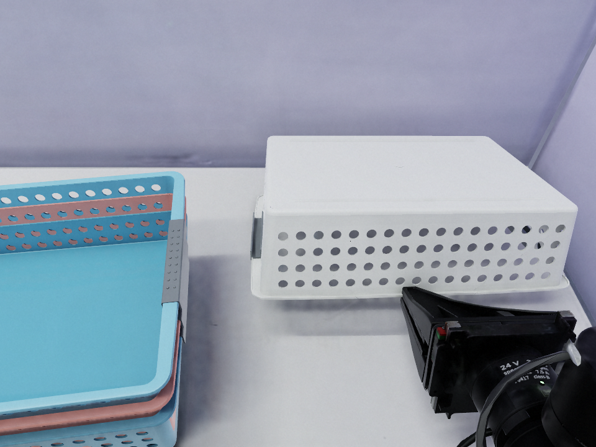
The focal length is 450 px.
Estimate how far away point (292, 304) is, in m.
0.47
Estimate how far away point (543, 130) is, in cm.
61.2
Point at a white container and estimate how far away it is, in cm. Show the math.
Position in the image: (460, 187)
Edges: (252, 218), (576, 218)
Apparent span = 576 − 252 = 324 px
Real span ≈ 31.2 cm
Distance = focal length × real span ÷ apparent span = 450 × 31.2 ÷ 324 = 43.3 cm
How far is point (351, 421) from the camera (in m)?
0.39
